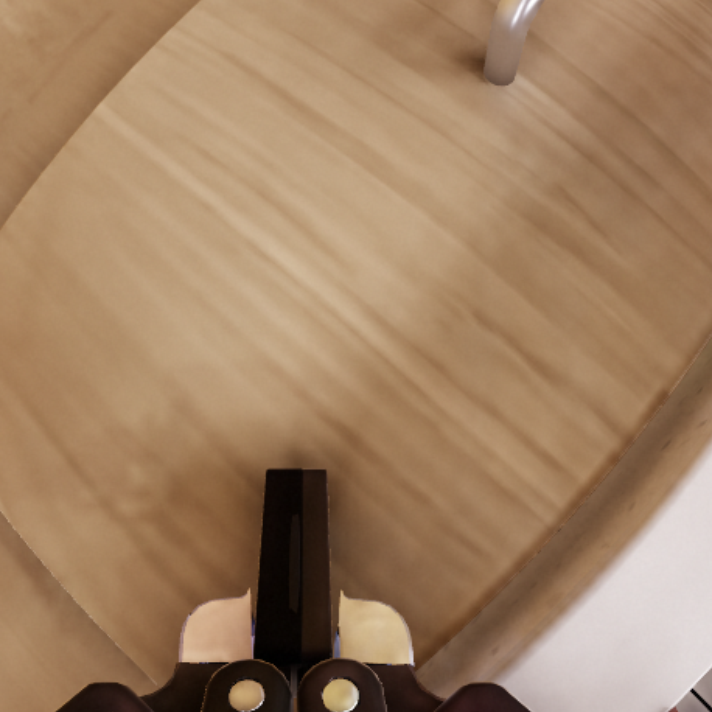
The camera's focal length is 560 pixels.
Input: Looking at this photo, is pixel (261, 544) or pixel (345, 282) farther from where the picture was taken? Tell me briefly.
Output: Probably pixel (345, 282).
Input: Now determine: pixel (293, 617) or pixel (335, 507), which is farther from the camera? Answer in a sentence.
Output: That would be pixel (335, 507).
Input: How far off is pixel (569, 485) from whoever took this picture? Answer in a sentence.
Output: I'd estimate 10.8 centimetres.
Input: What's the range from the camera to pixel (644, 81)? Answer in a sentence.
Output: I'd estimate 11.5 centimetres.
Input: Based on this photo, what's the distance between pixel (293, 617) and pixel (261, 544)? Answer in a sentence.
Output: It's about 1.4 centimetres.
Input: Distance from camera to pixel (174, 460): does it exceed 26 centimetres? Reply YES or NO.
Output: NO.
